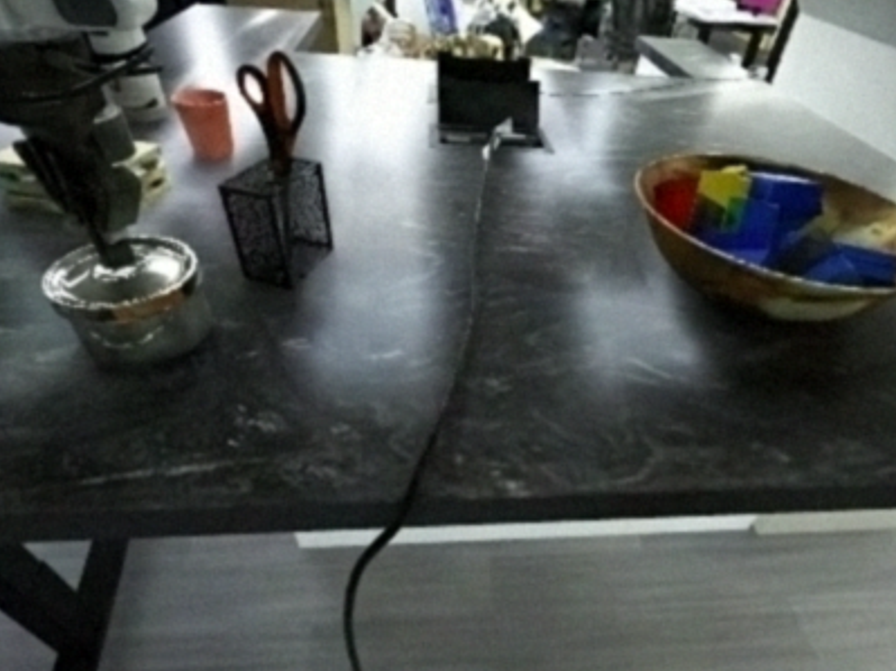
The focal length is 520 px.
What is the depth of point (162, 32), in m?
1.35
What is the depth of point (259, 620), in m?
1.25
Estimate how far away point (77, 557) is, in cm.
132.7
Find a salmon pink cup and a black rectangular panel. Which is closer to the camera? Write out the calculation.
Salmon pink cup: pixel (198, 113), depth ≈ 75.9 cm
Black rectangular panel: pixel (461, 104), depth ≈ 100.6 cm
Compare the depths: 75.9 < 100.6
Closer to the camera: salmon pink cup
